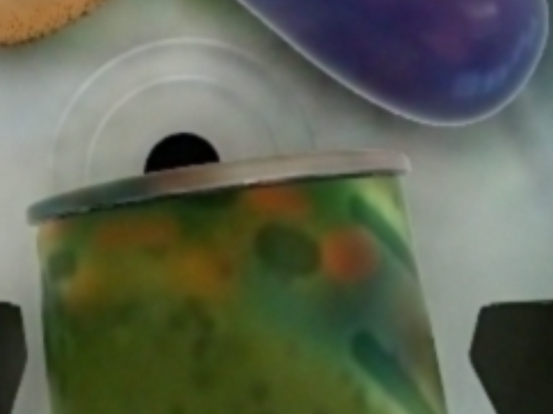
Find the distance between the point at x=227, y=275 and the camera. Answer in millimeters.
80
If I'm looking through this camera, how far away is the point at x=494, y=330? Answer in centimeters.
10.7
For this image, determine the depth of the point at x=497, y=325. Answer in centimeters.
10.6
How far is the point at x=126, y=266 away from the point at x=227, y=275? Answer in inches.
0.5
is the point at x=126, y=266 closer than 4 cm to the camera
No
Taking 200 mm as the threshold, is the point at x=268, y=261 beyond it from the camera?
No
